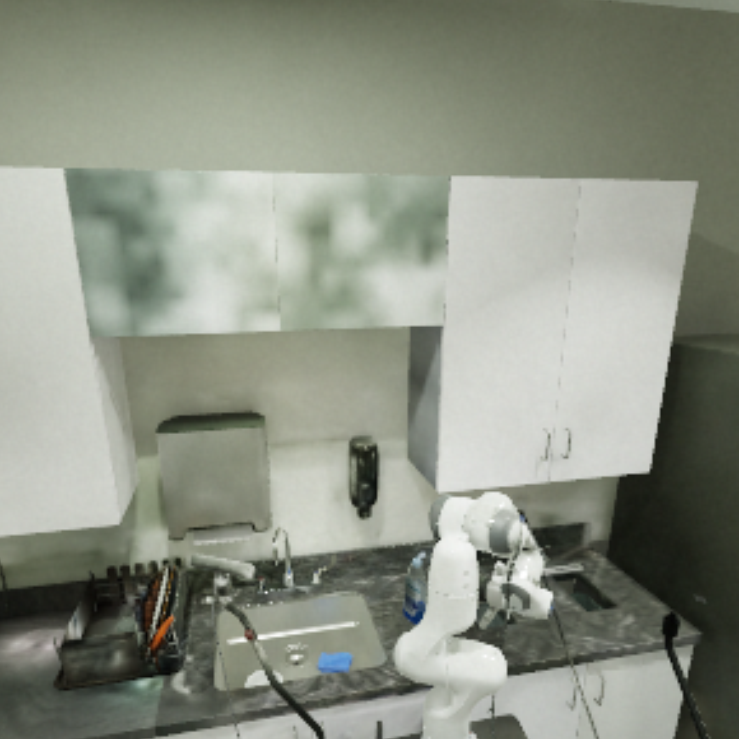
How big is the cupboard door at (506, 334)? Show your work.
Real size: about 93.1 cm
Endpoints: (500, 486), (514, 178)
Size in the image = sqrt((514 - 500)^2 + (486 - 178)^2) = 308 px
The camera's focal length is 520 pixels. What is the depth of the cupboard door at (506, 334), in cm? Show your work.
Depth = focal length * real size / size in the image = 520 * 93.1 / 308 = 157.2 cm
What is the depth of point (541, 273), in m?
1.55
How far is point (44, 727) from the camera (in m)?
1.39
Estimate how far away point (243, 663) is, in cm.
180.6
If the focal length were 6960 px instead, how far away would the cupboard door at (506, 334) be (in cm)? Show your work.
Depth = focal length * real size / size in the image = 6960 * 93.1 / 308 = 2103.8 cm
